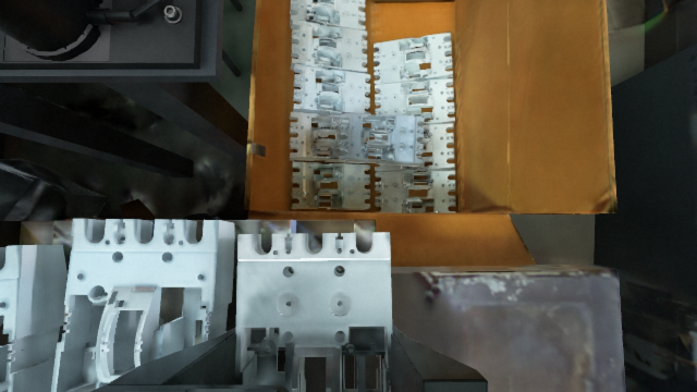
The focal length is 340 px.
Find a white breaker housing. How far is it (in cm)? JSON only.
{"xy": [341, 316], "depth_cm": 16.2}
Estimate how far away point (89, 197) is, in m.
0.94
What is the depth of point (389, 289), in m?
0.16
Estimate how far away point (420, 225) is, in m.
0.37
